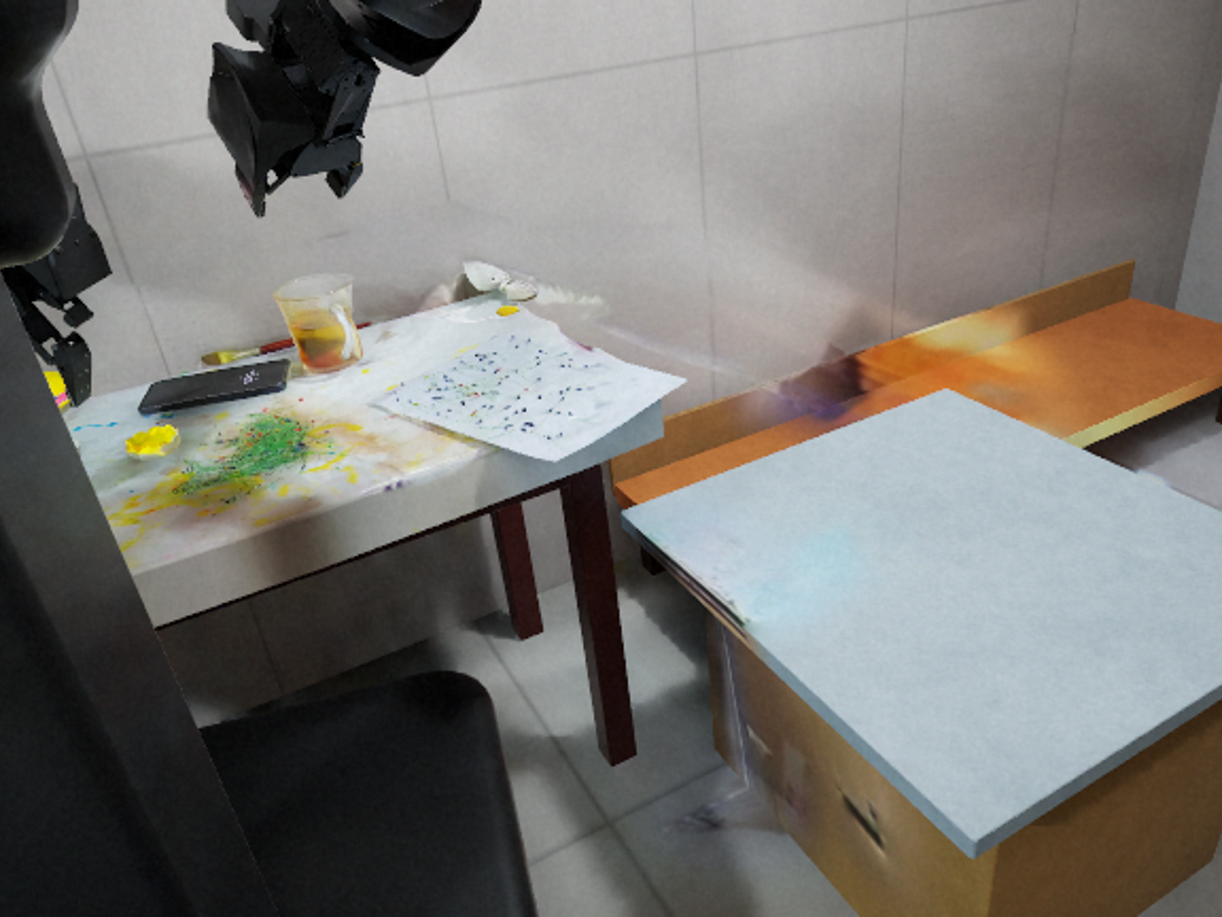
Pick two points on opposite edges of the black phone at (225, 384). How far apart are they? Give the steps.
Actual size ≈ 16.6 cm
Edge pixels: (142, 399), (288, 374)
Size in the image = sqrt((288 - 142)^2 + (399 - 374)^2) = 148 px
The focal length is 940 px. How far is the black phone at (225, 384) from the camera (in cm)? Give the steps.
Depth = focal length * actual size / size in the image = 940 * 16.6 / 148 = 105.4 cm
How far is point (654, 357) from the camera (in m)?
1.519
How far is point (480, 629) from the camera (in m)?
1.527
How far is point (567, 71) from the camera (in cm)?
126.4
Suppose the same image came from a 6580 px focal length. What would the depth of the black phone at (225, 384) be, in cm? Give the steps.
Depth = focal length * actual size / size in the image = 6580 * 16.6 / 148 = 738.0 cm
